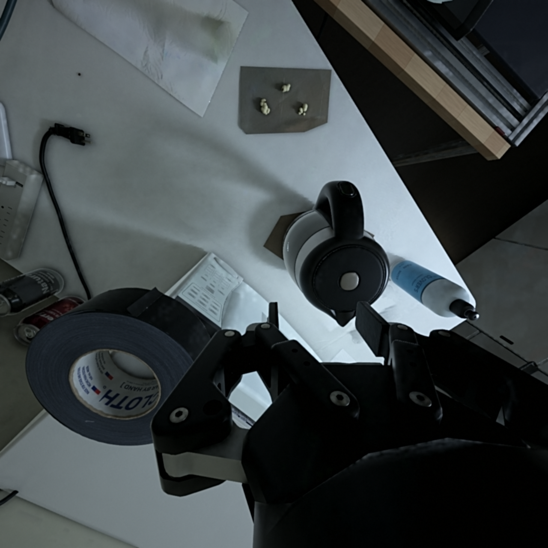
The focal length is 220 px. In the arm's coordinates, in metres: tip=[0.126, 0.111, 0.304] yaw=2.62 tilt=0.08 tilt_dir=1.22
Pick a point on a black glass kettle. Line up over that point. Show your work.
Black glass kettle: at (323, 239)
Spot straight below the gripper: (284, 230)
Gap right in the image ≈ 0.041 m
Gap up in the image ≈ 0.021 m, ignoring height (the point only appears below the landing spot because of the viewpoint)
Image right, in the arm's axes = (cos(yaw), sin(yaw)) = (cos(2.62), sin(2.62)) = (-0.867, 0.498)
Image up, in the arm's axes = (-sin(yaw), cos(yaw)) = (-0.498, -0.867)
Move = gap right × image right + gap up × image up = 0.041 × (-0.867, 0.498) + 0.021 × (-0.498, -0.867) = (-0.046, 0.002) m
Target = tip + move = (0.126, 0.111) + (-0.046, 0.002) = (0.080, 0.113) m
Length of the move = √((-0.046)² + 0.002²) = 0.046 m
Lined up before the move (within 0.02 m)? 0.046 ≥ 0.02, so no
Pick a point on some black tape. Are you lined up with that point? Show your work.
Black tape: at (114, 407)
Spot straight below the gripper: (284, 230)
Gap right in the image ≈ -0.187 m
Gap up in the image ≈ -0.116 m
Image right, in the arm's axes = (cos(yaw), sin(yaw)) = (cos(2.62), sin(2.62)) = (-0.867, 0.498)
Image up, in the arm's axes = (-sin(yaw), cos(yaw)) = (-0.498, -0.867)
Move = gap right × image right + gap up × image up = -0.187 × (-0.867, 0.498) + (-0.116) × (-0.498, -0.867) = (0.220, 0.007) m
Target = tip + move = (0.126, 0.111) + (0.220, 0.007) = (0.346, 0.118) m
Length of the move = √(0.220² + 0.007²) = 0.220 m
Lined up (within 0.02 m)? 0.220 ≥ 0.02, so no
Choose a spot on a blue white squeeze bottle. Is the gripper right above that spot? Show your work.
Blue white squeeze bottle: at (440, 298)
Spot straight below the gripper: (284, 230)
Gap right in the image ≈ 0.261 m
Gap up in the image ≈ -0.087 m
Image right, in the arm's axes = (cos(yaw), sin(yaw)) = (cos(2.62), sin(2.62)) = (-0.867, 0.498)
Image up, in the arm's axes = (-sin(yaw), cos(yaw)) = (-0.498, -0.867)
Move = gap right × image right + gap up × image up = 0.261 × (-0.867, 0.498) + (-0.087) × (-0.498, -0.867) = (-0.183, 0.205) m
Target = tip + move = (0.126, 0.111) + (-0.183, 0.205) = (-0.057, 0.316) m
Length of the move = √((-0.183)² + 0.205²) = 0.275 m
Lined up (within 0.02 m)? 0.275 ≥ 0.02, so no
